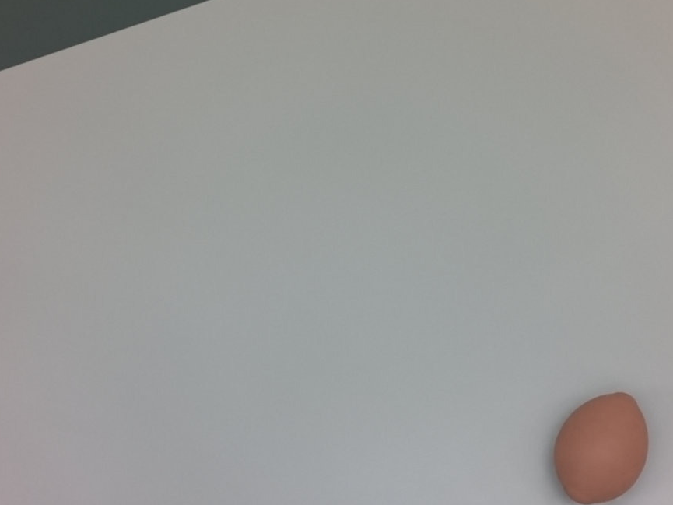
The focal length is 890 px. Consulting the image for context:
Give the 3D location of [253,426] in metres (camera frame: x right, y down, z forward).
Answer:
(-0.057, 0.119, 0.612)

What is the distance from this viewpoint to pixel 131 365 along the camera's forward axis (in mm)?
648

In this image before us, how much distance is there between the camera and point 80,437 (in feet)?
2.10

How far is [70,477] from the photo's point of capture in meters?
0.63

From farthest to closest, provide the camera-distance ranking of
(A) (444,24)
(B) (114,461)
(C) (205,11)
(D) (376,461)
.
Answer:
(C) (205,11)
(A) (444,24)
(B) (114,461)
(D) (376,461)

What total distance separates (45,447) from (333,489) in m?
0.22

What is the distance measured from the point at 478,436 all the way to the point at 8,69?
19.47 inches

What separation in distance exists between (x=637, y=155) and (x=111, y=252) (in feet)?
1.27

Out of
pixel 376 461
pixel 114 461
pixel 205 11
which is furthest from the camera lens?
pixel 205 11

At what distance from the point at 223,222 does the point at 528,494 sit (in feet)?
0.95

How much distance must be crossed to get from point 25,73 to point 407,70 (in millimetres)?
325

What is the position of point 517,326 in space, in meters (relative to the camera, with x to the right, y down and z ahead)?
(0.120, 0.049, 0.591)

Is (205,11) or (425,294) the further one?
(205,11)

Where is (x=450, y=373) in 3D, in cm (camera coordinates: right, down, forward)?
(7.5, 8.0, 59.2)

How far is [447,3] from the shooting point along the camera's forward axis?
680 mm

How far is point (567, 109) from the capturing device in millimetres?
630

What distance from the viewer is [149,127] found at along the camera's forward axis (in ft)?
2.32

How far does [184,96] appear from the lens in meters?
0.71

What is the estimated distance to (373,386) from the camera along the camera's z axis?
0.60 meters

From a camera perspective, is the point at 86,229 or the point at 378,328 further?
the point at 86,229

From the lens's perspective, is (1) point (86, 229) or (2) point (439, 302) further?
(1) point (86, 229)

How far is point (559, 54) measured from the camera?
645 mm

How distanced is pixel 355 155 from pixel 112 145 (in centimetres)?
19.9
